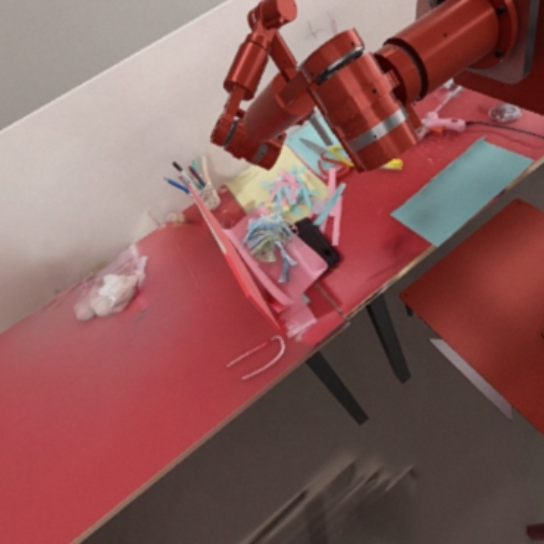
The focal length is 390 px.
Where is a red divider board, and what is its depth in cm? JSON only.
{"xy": [228, 258], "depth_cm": 73.2}
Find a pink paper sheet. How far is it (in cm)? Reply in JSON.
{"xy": [297, 322], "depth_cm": 76.0}
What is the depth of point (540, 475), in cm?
108.4
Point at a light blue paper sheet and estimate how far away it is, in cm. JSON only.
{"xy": [481, 162], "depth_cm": 88.4}
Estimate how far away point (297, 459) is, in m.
1.295
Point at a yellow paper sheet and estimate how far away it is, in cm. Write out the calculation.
Position in the image: (258, 193)
Edge pixels: (235, 200), (298, 158)
Apparent size = sqrt((298 - 235)**2 + (200 - 158)**2) = 76 px
Real size ~ 21.3 cm
Depth = focal length * real size / apparent size = 390 * 21.3 / 76 = 109.3 cm
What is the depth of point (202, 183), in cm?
103.2
